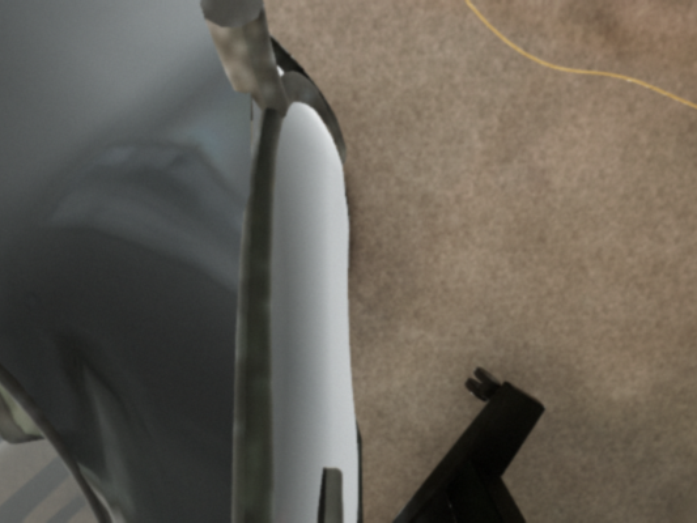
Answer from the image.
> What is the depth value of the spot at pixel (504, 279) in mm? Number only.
636
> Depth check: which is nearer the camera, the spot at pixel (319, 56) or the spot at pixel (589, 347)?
spot at pixel (319, 56)
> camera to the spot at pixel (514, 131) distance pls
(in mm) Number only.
584
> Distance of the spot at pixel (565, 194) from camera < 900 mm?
yes
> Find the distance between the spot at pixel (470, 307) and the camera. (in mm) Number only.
645
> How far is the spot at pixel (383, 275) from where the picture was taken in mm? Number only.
628
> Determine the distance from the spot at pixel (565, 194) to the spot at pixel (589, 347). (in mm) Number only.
294
